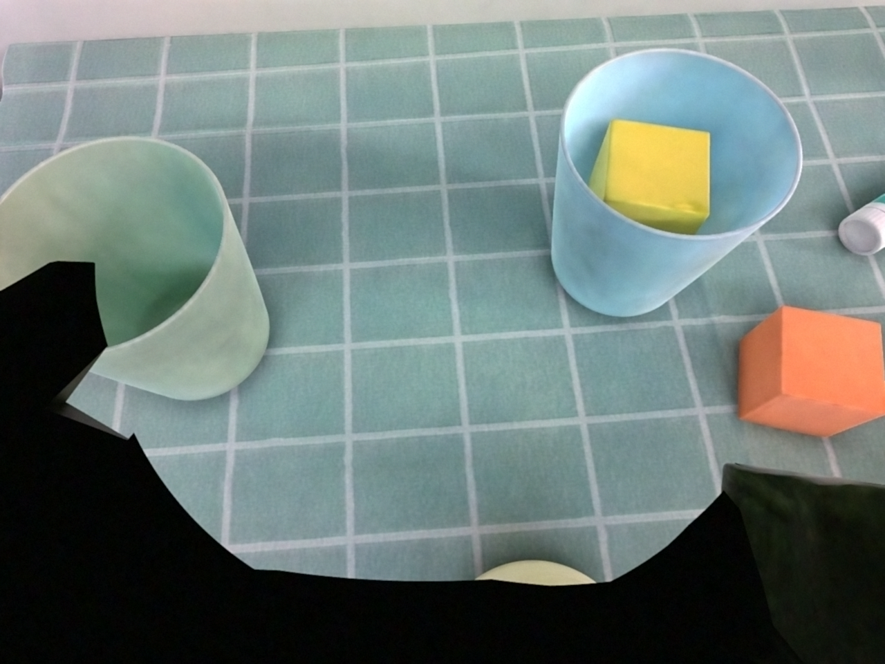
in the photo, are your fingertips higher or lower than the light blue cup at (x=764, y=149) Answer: Lower.
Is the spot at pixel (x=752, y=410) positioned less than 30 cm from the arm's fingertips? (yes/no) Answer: Yes.
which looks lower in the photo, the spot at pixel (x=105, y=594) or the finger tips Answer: The spot at pixel (x=105, y=594).
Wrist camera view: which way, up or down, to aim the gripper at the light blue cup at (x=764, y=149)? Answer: Up.
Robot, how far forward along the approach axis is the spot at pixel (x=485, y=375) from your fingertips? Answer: Roughly 14.7 cm.
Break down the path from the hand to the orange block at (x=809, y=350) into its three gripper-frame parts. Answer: Right: 13.4 cm / up: 2.0 cm / forward: 11.2 cm.
